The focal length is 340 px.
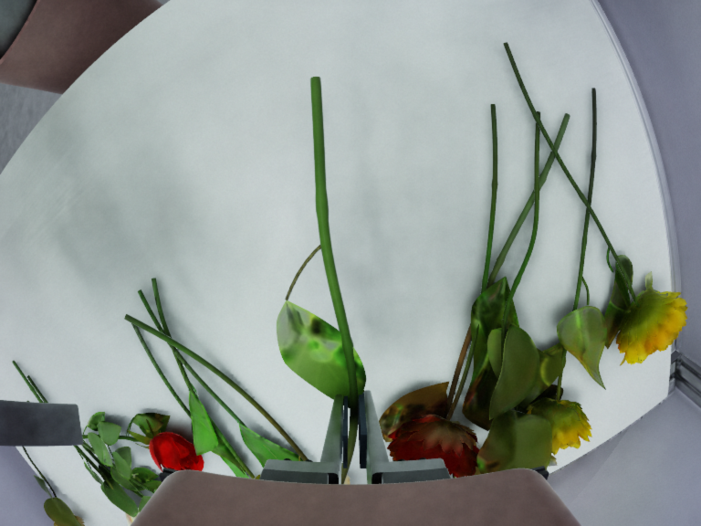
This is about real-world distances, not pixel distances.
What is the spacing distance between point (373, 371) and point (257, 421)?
0.419 feet

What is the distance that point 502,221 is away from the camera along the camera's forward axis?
0.246 m

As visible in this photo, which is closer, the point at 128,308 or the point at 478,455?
the point at 478,455

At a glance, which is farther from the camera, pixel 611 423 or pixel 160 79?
pixel 611 423

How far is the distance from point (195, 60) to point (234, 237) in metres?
0.154

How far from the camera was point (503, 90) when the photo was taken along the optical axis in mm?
223

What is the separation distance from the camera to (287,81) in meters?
0.229

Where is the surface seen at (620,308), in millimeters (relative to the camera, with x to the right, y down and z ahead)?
(255, 43, 249)

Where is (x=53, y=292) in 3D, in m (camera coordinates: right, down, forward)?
(-0.335, 0.033, 0.280)

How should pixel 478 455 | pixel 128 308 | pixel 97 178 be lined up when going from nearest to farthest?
pixel 478 455 → pixel 97 178 → pixel 128 308

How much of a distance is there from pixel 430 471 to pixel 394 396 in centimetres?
19.0

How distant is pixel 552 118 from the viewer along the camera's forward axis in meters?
0.225

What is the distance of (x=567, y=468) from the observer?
0.323 m

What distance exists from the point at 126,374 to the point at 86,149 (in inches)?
9.24

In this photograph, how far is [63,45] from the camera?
20.2cm

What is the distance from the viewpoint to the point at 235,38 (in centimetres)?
22.0

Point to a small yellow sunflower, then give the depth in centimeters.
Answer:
(578, 335), 24.4 centimeters

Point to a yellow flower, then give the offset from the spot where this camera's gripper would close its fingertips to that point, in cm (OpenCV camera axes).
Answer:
(643, 324), offset (26.0, -2.8, 3.8)

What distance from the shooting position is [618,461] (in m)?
0.281
